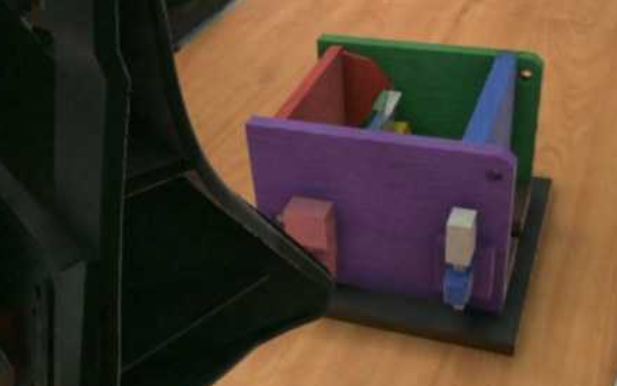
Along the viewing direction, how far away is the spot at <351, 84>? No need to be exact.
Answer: The camera is 20 in from the spot at <351, 84>.
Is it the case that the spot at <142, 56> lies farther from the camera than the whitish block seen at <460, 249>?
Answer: no
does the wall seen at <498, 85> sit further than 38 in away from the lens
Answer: no
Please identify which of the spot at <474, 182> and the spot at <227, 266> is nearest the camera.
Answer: The spot at <227, 266>, I think.
